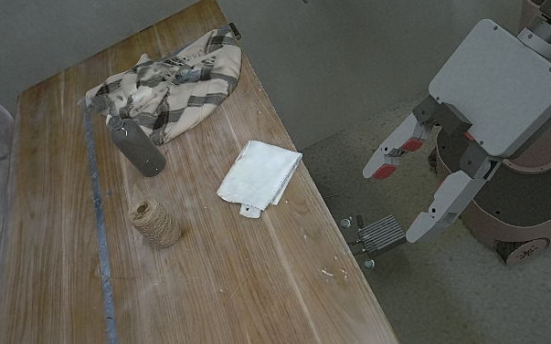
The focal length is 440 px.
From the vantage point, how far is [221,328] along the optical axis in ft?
2.500

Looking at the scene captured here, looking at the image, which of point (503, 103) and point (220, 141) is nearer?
point (503, 103)

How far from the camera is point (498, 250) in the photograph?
146.8 cm

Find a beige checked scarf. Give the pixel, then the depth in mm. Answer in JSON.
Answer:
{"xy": [138, 95], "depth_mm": 1170}

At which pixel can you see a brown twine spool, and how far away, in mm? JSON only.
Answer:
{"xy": [157, 230], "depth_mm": 850}

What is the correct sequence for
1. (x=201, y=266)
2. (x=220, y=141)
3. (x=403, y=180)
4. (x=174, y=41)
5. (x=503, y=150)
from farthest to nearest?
(x=403, y=180) > (x=174, y=41) > (x=220, y=141) > (x=201, y=266) > (x=503, y=150)

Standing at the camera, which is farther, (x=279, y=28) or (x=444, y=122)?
(x=279, y=28)

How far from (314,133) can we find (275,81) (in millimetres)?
380

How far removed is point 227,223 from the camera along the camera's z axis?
89.2 centimetres

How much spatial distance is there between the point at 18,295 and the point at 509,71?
3.298ft

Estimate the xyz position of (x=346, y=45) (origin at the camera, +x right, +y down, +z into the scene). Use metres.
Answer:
(0.283, -0.505, 1.778)

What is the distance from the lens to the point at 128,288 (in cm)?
87.1

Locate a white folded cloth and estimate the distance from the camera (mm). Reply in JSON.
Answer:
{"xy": [263, 170], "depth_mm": 929}

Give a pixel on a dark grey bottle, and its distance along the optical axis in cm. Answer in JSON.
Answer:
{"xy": [126, 128], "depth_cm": 93.7}

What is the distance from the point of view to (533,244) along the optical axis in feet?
4.645

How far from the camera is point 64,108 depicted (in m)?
1.333

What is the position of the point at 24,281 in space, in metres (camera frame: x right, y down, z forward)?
(-0.554, 0.241, 0.966)

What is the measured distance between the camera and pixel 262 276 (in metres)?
0.798

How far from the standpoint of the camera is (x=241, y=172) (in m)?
0.942

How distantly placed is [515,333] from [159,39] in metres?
1.448

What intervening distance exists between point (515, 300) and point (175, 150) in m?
1.188
